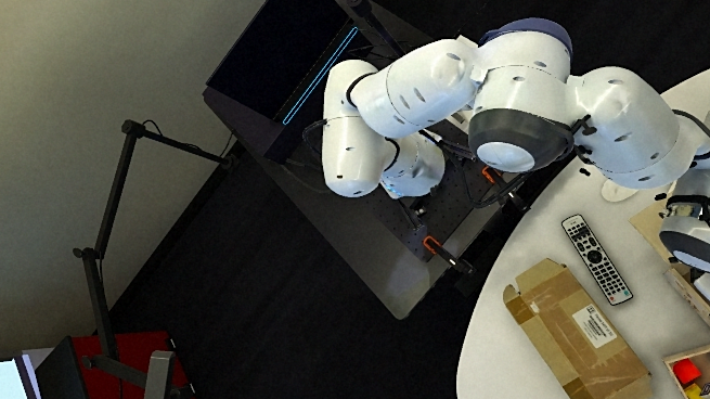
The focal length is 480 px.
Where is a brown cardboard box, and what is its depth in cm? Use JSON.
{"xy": [563, 325], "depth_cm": 103.2}
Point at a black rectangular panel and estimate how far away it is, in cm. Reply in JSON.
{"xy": [291, 13], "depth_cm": 114.4}
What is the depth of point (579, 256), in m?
1.109
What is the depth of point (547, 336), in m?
1.032
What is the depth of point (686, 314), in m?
0.987
